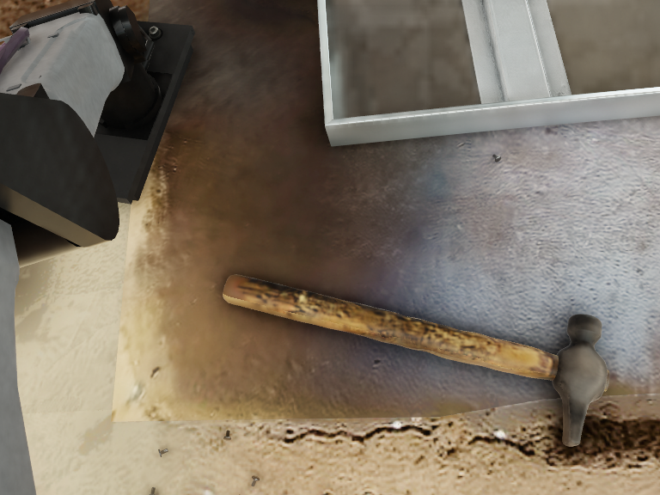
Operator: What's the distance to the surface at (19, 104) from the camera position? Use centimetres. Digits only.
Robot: 19.2
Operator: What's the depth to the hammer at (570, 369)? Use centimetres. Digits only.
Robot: 41.5
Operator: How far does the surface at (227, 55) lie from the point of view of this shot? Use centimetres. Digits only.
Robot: 59.8
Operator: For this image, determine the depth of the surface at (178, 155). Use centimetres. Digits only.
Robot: 55.3
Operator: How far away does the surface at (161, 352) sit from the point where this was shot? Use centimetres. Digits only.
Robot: 47.6
